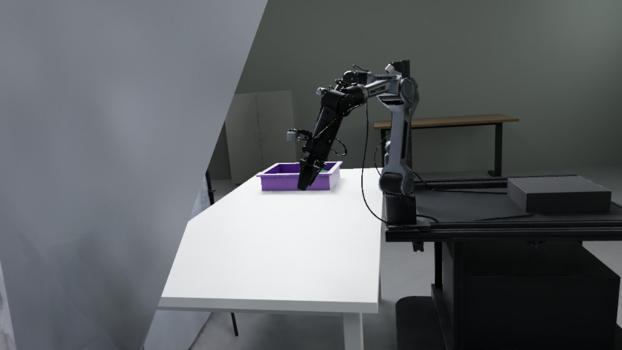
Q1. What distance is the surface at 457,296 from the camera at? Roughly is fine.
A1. 1.3 meters.

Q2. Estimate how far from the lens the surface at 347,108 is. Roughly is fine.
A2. 1.0 meters.

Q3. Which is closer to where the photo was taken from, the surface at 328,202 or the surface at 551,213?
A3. The surface at 551,213.

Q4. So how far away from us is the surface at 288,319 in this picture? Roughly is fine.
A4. 2.2 meters.

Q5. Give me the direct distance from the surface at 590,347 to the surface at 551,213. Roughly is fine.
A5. 0.5 meters.

